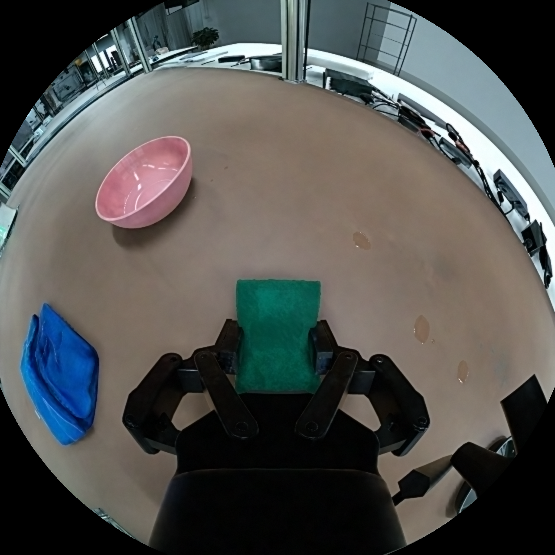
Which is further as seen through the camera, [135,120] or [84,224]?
[135,120]

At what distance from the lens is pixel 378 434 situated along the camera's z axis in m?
0.064

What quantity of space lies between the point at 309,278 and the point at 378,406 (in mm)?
130

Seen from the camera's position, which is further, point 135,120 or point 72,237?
point 135,120

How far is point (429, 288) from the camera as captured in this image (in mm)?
191

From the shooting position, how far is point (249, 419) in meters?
0.065

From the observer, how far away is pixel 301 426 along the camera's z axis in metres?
0.062

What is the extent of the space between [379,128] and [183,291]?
17.07 inches

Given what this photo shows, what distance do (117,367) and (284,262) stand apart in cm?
21.9

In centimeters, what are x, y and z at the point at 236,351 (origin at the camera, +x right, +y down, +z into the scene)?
(-2.6, 4.8, 12.4)

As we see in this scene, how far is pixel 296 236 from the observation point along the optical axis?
8.25 inches

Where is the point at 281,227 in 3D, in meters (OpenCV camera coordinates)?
(0.004, -0.052, 0.213)

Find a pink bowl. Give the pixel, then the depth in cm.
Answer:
(145, 181), 22.7 cm

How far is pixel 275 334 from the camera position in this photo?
15.2cm

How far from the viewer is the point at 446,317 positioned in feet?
0.591

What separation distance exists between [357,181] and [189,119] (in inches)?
13.83

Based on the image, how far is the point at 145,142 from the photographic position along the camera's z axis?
28.5cm

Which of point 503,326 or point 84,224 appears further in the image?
point 84,224

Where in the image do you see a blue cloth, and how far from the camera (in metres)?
(73,377), 0.132 metres
